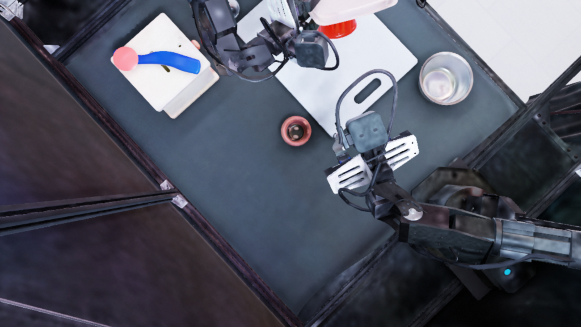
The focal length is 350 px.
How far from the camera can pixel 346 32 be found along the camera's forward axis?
0.729m

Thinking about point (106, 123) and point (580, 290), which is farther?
point (106, 123)

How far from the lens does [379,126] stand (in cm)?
47.6

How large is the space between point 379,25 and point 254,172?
1.511ft

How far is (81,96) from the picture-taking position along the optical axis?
81.5cm

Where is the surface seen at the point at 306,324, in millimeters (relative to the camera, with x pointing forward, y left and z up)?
(801, -36, -366)

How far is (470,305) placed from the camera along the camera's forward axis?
2.584 feet

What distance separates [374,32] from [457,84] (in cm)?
23.2

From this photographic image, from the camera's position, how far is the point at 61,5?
84.4 centimetres

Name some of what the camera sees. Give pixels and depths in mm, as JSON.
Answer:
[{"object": "blue utensil", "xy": [192, 65], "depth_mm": 716}, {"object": "silver metal bowl", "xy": [450, 76], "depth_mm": 840}]

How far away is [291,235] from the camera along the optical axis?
825 millimetres

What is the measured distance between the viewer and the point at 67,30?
0.841 m

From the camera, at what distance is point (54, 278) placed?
0.339m

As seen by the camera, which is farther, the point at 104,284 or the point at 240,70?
the point at 240,70

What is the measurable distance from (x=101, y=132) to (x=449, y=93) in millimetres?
803

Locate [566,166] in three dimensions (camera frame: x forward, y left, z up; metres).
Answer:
(0.839, -0.658, -0.006)

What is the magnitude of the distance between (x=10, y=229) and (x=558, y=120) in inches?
58.42

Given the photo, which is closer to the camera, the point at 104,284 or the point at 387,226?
the point at 104,284
